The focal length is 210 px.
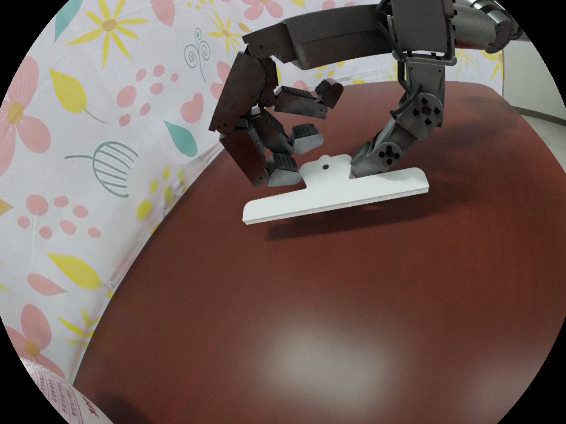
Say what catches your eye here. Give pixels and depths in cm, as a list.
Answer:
- white bag clip [354,192]: 14.3 cm

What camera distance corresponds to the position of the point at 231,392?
0.11 m

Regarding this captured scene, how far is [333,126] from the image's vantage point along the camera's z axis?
0.31 metres

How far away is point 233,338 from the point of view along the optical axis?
0.458 feet

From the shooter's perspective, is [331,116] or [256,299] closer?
[256,299]

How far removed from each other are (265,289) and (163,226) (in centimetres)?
23.4

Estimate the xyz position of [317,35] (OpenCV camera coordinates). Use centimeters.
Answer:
(1.9, -9.5, 8.3)

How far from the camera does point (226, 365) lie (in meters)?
0.12

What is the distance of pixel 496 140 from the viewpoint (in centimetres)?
15.5

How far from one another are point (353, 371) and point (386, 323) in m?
0.04

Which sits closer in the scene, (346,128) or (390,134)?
(390,134)

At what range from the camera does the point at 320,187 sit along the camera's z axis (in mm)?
157

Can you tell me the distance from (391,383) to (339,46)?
7.77 inches

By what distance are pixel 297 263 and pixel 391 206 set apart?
0.10 m

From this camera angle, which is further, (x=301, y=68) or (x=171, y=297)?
(x=171, y=297)

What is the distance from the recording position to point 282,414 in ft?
0.29

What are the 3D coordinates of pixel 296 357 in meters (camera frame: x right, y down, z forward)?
(0.009, 0.098, 0.115)

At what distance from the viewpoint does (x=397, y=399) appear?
0.235 feet
